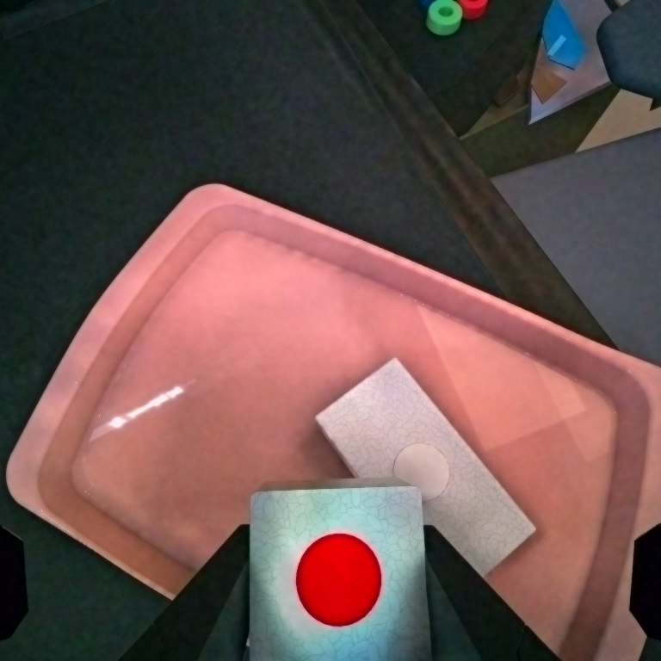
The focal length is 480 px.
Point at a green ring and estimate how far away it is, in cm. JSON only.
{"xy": [438, 14], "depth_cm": 52.1}
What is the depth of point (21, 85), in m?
0.241
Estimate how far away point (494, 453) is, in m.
0.181
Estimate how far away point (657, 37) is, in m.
0.466
